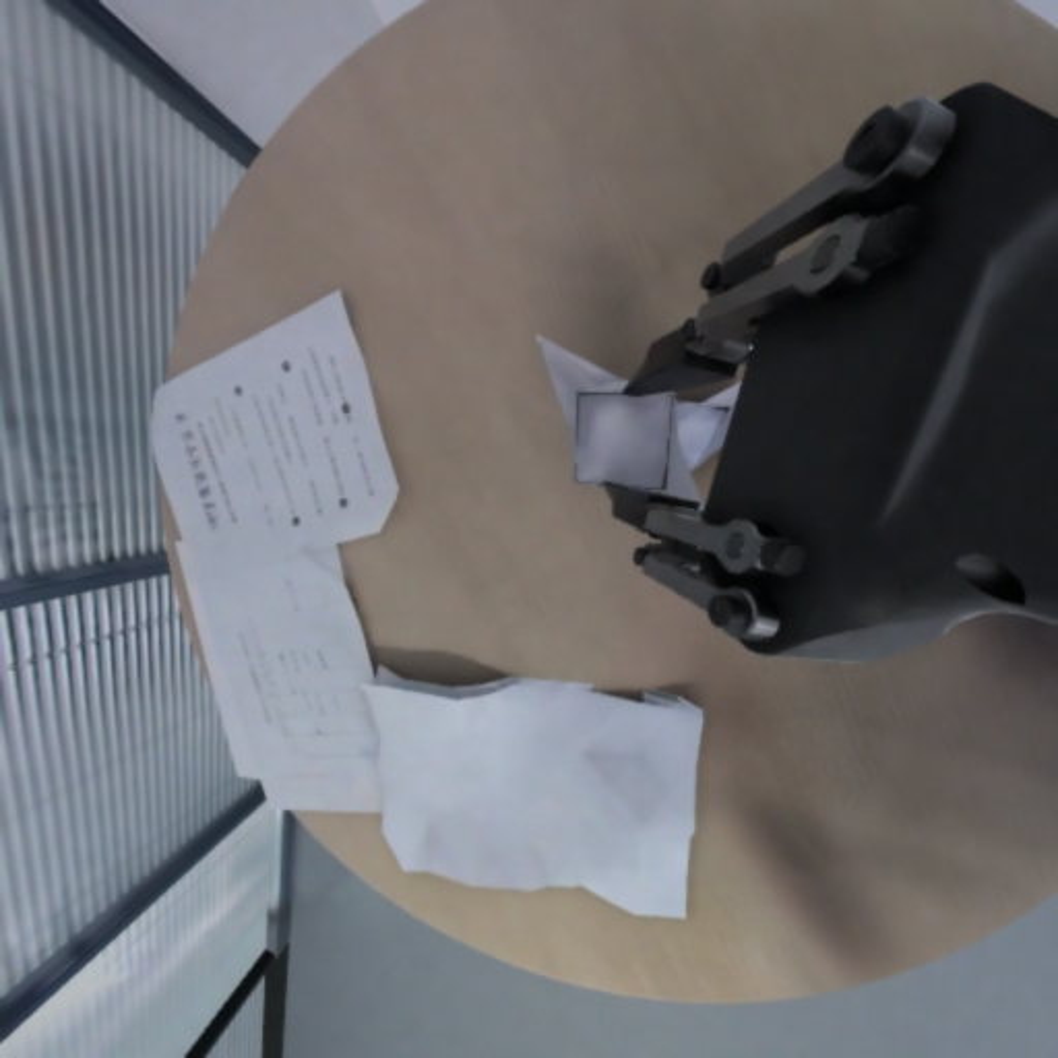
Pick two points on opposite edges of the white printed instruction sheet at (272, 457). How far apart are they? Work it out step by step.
Actual size ≈ 20.5 cm
Edge pixels: (241, 343), (299, 553)
Size in pixels = √((299 - 241)² + (553 - 343)²) = 218 px
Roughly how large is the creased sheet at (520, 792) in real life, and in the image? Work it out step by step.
Actual size ≈ 29.2 cm
Edge pixels: (380, 779), (693, 809)
Size in pixels = √((693 - 380)² + (809 - 779)²) = 314 px
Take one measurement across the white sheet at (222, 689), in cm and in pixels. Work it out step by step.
Actual size ≈ 29.5 cm
Edge pixels: (177, 541), (249, 779)
Size in pixels = √((249 - 177)² + (779 - 541)²) = 249 px
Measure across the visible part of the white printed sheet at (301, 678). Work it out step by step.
Actual size ≈ 28.8 cm
Edge pixels: (265, 562), (344, 811)
Size in pixels = √((344 - 265)² + (811 - 562)²) = 261 px
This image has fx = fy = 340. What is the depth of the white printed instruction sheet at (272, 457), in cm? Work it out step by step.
Distance = focal length × actual size / size in pixels = 340 × 20.5 / 218 = 32.0 cm
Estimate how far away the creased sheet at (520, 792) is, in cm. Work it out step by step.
Distance = focal length × actual size / size in pixels = 340 × 29.2 / 314 = 31.6 cm
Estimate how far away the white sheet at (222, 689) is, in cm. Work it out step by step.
Distance = focal length × actual size / size in pixels = 340 × 29.5 / 249 = 40.3 cm
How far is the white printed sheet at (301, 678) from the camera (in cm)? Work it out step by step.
Distance = focal length × actual size / size in pixels = 340 × 28.8 / 261 = 37.5 cm
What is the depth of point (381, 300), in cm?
28.4
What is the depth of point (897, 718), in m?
0.233
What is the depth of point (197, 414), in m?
0.351
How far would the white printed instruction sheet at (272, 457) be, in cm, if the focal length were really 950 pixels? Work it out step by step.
Distance = focal length × actual size / size in pixels = 950 × 20.5 / 218 = 89.3 cm
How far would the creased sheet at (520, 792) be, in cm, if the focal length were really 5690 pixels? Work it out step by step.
Distance = focal length × actual size / size in pixels = 5690 × 29.2 / 314 = 529.1 cm
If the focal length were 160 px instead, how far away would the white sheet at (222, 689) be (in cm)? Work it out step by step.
Distance = focal length × actual size / size in pixels = 160 × 29.5 / 249 = 19.0 cm
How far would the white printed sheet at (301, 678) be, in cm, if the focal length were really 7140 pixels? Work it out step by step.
Distance = focal length × actual size / size in pixels = 7140 × 28.8 / 261 = 787.9 cm
